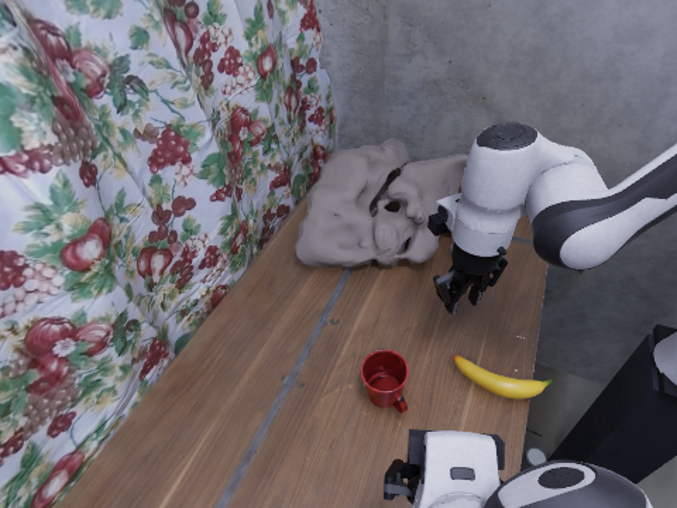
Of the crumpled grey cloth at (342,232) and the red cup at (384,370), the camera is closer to the red cup.
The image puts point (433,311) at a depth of 38.2 inches.
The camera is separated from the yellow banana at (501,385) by 31.0 inches.
